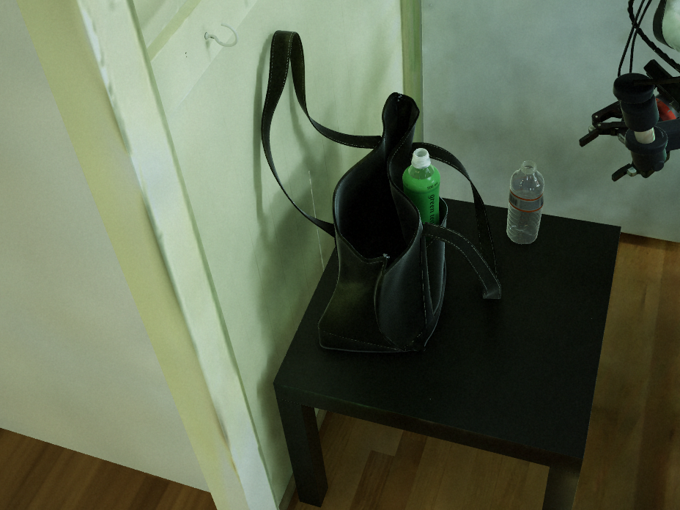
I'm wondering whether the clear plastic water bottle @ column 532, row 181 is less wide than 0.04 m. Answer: no
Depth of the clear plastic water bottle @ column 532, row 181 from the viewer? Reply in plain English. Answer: It's roughly 1.65 m from the lens.
